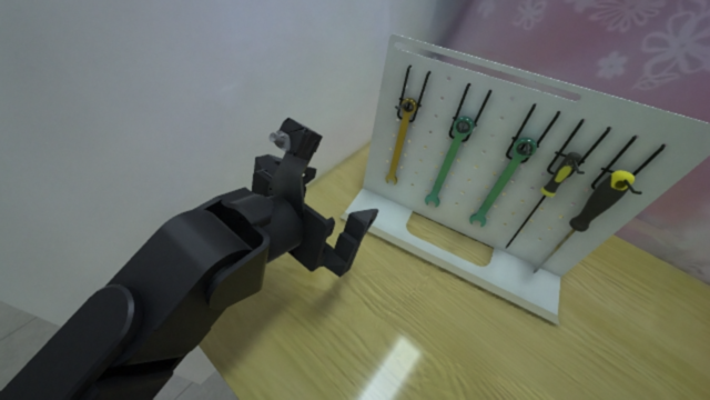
How far is the gold wrench at pixel column 398, row 141 from where the picture was taken? [centimetres]
Answer:
44.1 cm
The white pegboard at pixel column 616, row 113 nearer to the lens than the spot at pixel column 455, row 259?
Answer:
yes
What distance separates the gold wrench at pixel column 398, row 141 from the spot at pixel column 584, row 155? [centimetres]
Answer:
22.9 cm
10 cm — is the spot at pixel column 292, row 137 closer than that to the camera?
Answer:
no
Identify whichever of the spot at pixel column 584, row 155 and the green wrench at pixel column 496, row 189 lies farther from the camera.
Answer:
the green wrench at pixel column 496, row 189
